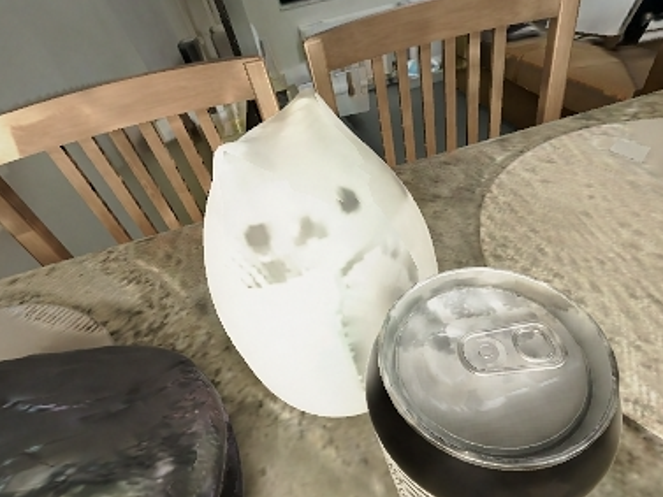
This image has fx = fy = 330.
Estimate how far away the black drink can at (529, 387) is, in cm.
7.9
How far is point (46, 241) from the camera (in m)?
0.548
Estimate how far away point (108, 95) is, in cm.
48.2
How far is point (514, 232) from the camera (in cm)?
27.4
